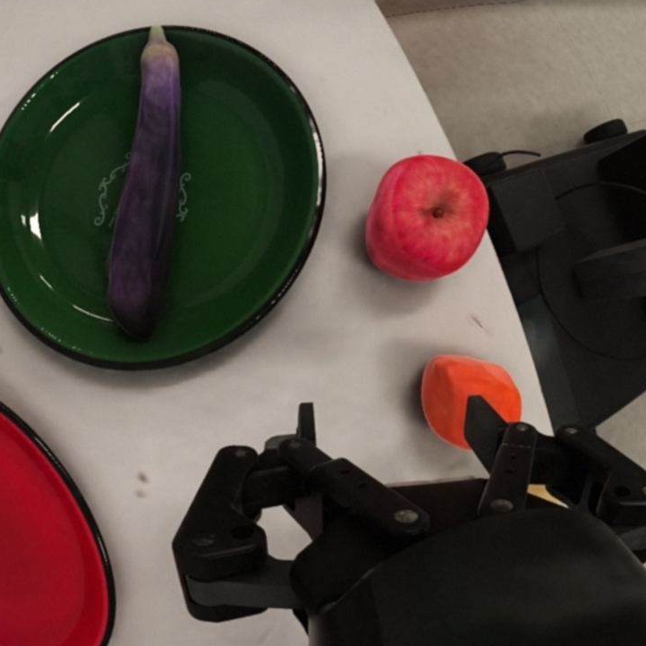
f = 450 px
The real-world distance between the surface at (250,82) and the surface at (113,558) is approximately 33.4 cm.
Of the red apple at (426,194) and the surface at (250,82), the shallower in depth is the red apple at (426,194).
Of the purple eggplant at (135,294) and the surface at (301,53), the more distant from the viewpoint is the surface at (301,53).
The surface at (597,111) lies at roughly 93.2 cm from the camera.
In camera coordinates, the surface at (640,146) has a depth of 64.7 cm.
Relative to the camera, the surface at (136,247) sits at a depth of 23.9 cm.
